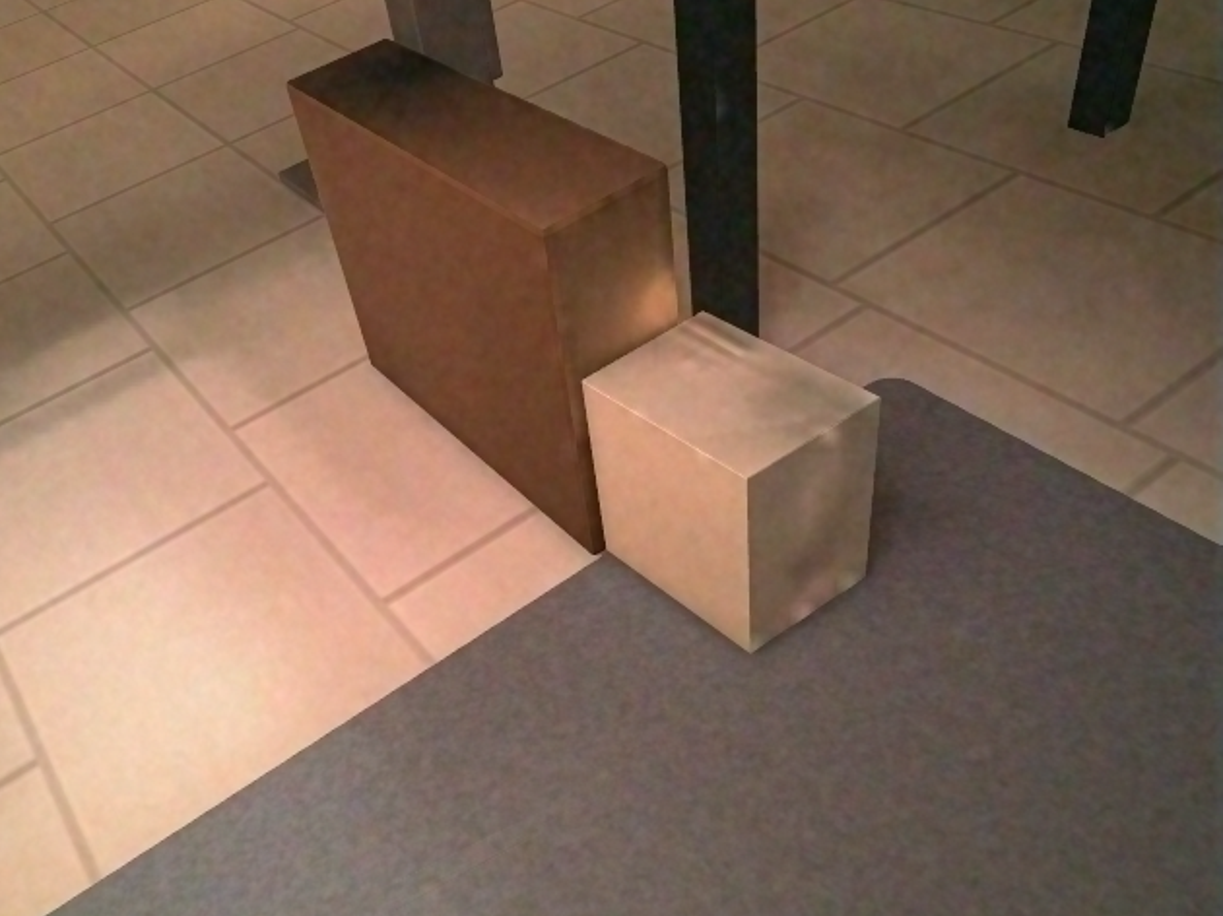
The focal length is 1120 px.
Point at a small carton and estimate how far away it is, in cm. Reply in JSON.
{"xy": [756, 509], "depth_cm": 79.1}
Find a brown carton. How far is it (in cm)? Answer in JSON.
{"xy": [412, 175], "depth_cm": 91.4}
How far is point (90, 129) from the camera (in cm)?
195.5
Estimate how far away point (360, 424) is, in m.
1.214
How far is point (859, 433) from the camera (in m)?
0.810
